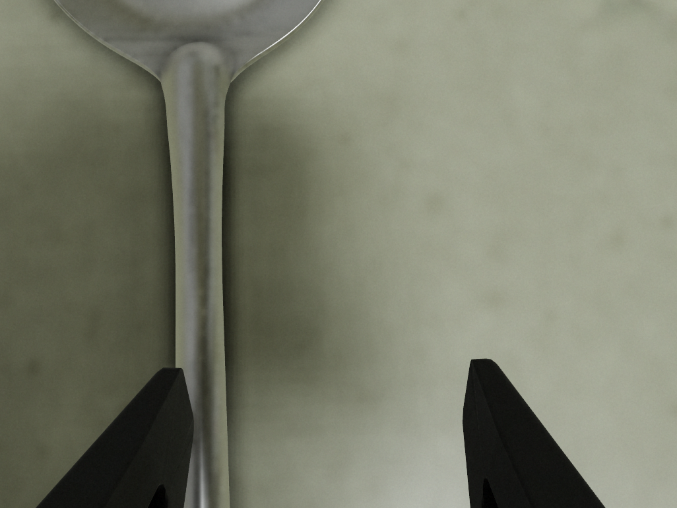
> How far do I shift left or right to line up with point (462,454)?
Right: 3.2 centimeters.
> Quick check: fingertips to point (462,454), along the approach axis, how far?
Approximately 3.4 centimeters.
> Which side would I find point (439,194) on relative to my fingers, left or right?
Right.
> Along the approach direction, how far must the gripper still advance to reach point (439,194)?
Approximately 7.9 centimeters.
